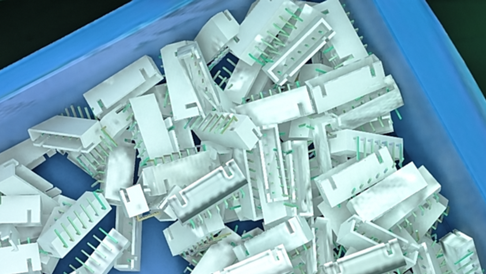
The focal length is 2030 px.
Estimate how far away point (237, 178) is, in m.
0.518
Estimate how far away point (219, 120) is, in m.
0.528
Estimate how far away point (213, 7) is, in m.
0.524
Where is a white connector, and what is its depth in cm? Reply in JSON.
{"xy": [194, 197], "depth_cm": 51.8}
